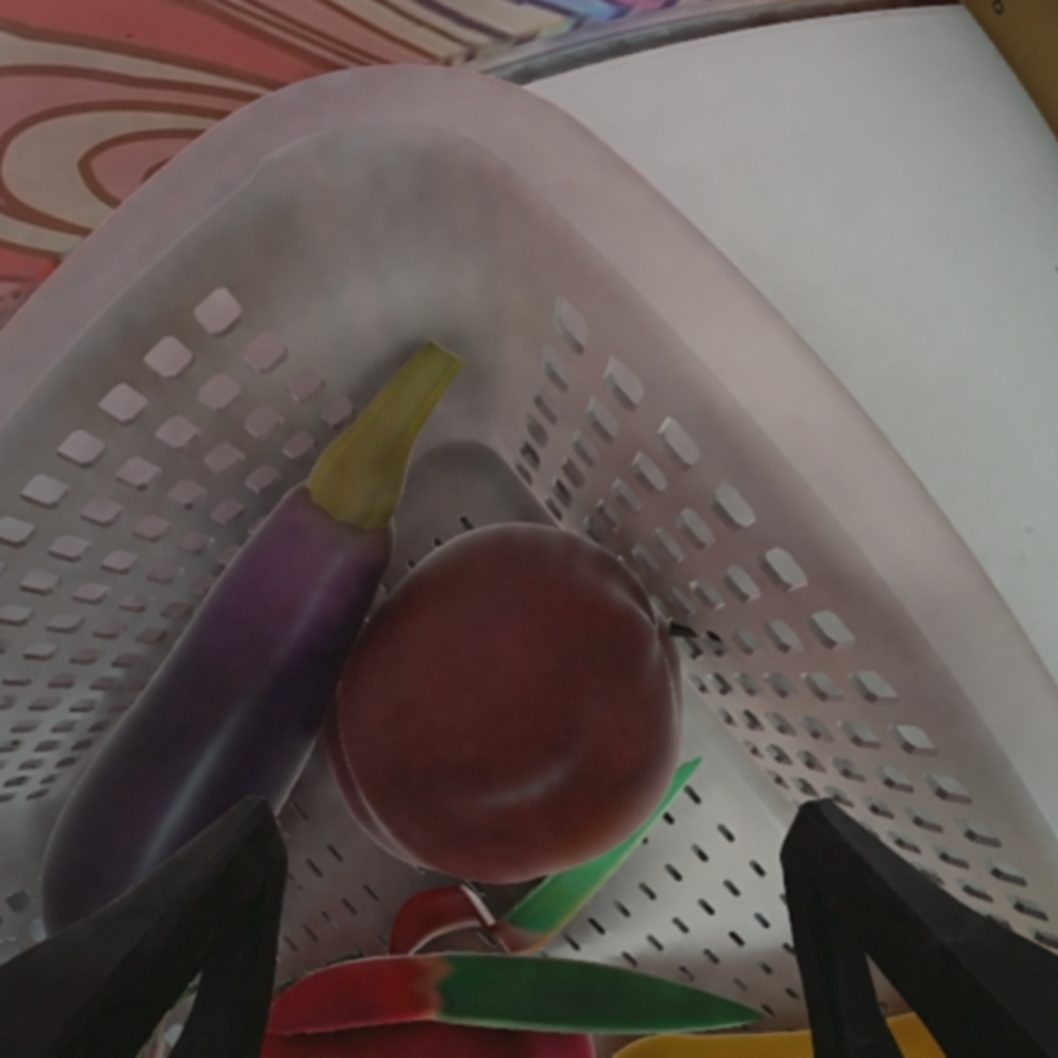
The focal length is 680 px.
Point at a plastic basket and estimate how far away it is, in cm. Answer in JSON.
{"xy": [476, 200], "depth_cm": 8.2}
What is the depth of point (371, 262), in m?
0.099
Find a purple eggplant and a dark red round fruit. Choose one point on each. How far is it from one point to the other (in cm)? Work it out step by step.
Purple eggplant: at (316, 560), depth ≈ 11.6 cm
Dark red round fruit: at (555, 662), depth ≈ 10.7 cm
Gap in the image plane ≈ 4.5 cm
Depth gap = 11.6 − 10.7 = 0.9 cm
Distance = √(gap in the image plane² + depth gap²) = √(4.5² + 0.9²) = 4.6 cm
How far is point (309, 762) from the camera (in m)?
0.170
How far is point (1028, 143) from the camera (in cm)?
18.1
